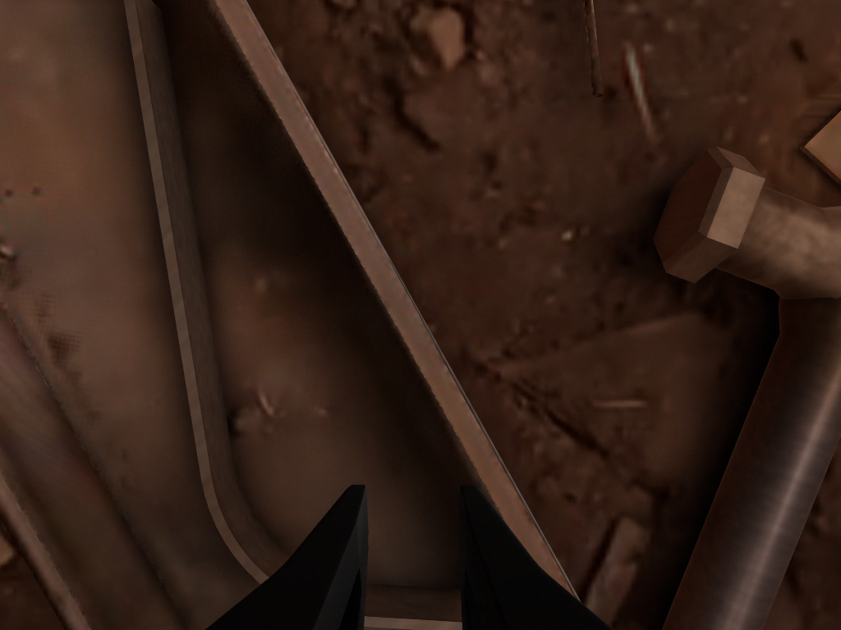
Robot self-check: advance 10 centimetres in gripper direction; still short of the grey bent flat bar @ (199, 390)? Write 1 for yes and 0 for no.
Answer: 0
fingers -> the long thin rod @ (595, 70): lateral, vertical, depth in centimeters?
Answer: right: 5.3, then up: 7.3, then forward: 10.4
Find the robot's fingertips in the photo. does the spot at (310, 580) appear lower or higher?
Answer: lower
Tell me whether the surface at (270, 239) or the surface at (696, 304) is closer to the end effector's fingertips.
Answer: surface at (270, 239)
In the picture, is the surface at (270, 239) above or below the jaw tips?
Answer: above
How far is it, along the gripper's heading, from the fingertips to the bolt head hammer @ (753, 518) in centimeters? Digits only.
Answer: 4.3
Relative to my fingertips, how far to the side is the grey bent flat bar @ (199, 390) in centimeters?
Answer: left: 6.1
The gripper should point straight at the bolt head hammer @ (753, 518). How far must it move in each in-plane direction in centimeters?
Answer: right: 9.6, then down: 4.2
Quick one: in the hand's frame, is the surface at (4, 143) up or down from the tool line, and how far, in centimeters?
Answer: up: 5.1
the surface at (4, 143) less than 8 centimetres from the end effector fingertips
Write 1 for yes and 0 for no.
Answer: 0
